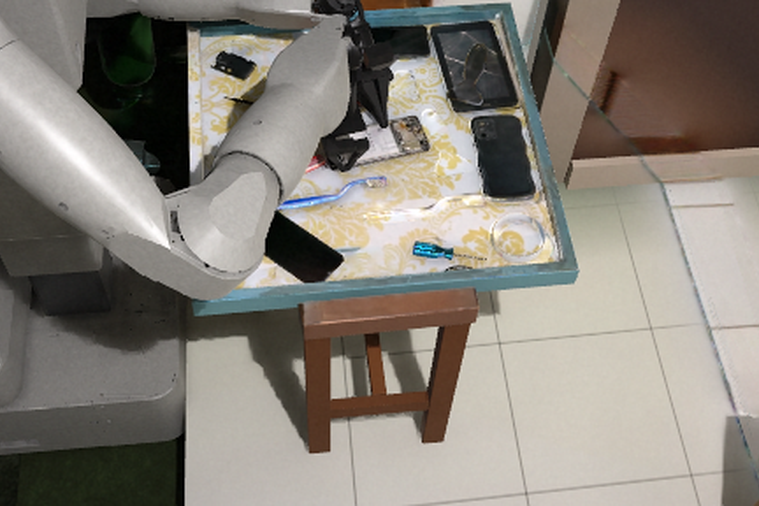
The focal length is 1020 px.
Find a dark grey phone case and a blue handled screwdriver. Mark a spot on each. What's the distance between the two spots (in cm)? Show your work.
Dark grey phone case: at (505, 143), depth ~ 163.4 cm
Blue handled screwdriver: at (424, 248), depth ~ 150.8 cm
Offset across the image ~ 21.8 cm
Depth offset = 163.4 - 150.8 = 12.6 cm
Total distance = sqrt(offset across the image**2 + depth offset**2) = sqrt(21.8**2 + 12.6**2) = 25.2 cm
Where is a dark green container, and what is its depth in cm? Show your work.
Pixel: (136, 53)
Edge pixels: (100, 53), (154, 46)
Span in the image = sqrt((154 - 100)**2 + (53 - 46)**2) = 54 px
True span ~ 10.8 cm
Depth = focal length * true span / span in the image = 1020 * 10.8 / 54 = 204.0 cm
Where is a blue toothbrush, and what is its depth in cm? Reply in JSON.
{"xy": [318, 201], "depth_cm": 156.3}
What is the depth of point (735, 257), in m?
2.112
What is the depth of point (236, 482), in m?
1.819
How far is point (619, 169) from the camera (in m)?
2.158
